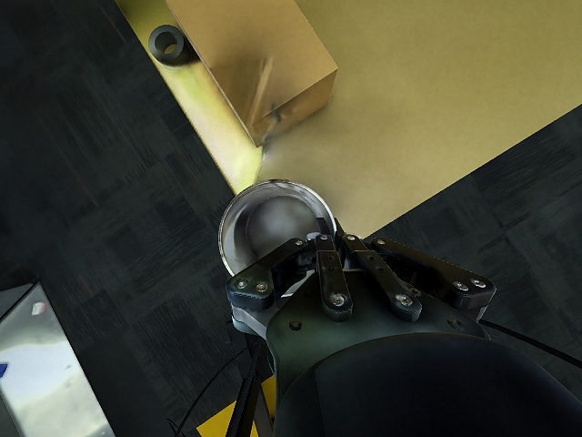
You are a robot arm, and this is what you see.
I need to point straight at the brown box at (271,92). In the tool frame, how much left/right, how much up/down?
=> 5.5 cm to the left, 12.5 cm up
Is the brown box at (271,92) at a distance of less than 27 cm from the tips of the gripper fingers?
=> yes
